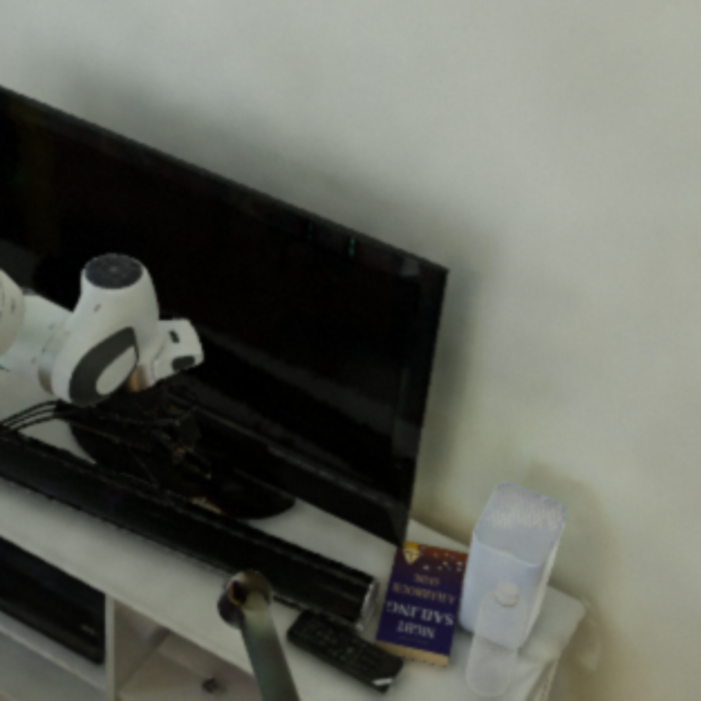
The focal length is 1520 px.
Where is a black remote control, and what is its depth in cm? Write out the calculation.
Pixel: (348, 655)
Edges: (293, 623), (396, 679)
Span in the image = √((396 − 293)² + (679 − 623)²) = 117 px
Physical span ≈ 16.2 cm
Depth = focal length × physical span ÷ span in the image = 1520 × 16.2 ÷ 117 = 210.5 cm
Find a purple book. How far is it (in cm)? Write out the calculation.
Pixel: (415, 623)
Edges: (385, 594), (458, 610)
Span in the image = √((458 − 385)² + (610 − 594)²) = 75 px
Physical span ≈ 10.5 cm
Depth = focal length × physical span ÷ span in the image = 1520 × 10.5 ÷ 75 = 212.8 cm
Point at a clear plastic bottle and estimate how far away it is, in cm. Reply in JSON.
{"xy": [498, 637], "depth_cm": 197.0}
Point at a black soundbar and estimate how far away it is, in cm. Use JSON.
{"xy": [200, 531], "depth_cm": 215.8}
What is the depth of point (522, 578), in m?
2.023
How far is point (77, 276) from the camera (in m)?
2.257
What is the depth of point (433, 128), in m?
1.935
